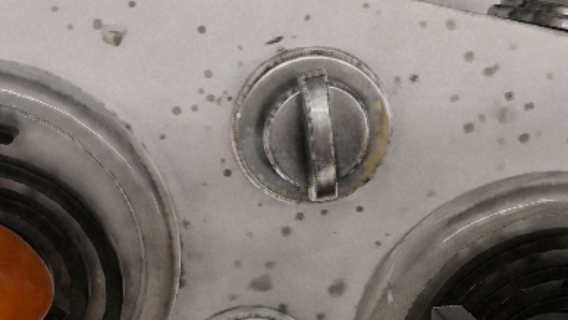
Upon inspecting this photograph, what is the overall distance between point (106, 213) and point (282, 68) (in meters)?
0.075

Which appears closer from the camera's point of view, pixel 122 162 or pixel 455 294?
pixel 122 162

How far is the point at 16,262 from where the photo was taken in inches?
7.78

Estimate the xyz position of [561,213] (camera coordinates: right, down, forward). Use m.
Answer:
(0.093, 0.018, 0.244)

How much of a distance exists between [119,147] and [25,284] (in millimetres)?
51

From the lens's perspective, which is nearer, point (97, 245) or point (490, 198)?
point (97, 245)

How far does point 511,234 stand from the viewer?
0.249m

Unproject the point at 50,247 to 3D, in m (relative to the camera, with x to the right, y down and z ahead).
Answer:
(-0.078, 0.029, 0.230)

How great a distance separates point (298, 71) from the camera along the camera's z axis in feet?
0.740

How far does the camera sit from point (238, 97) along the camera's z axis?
22.9 cm

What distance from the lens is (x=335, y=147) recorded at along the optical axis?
22.8 centimetres

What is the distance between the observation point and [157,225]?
228 millimetres

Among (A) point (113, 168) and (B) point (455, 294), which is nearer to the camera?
(A) point (113, 168)

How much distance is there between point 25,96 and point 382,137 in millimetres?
115

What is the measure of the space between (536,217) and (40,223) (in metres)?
0.166

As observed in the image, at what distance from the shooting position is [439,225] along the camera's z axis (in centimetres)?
24.4

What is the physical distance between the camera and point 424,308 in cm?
25.3
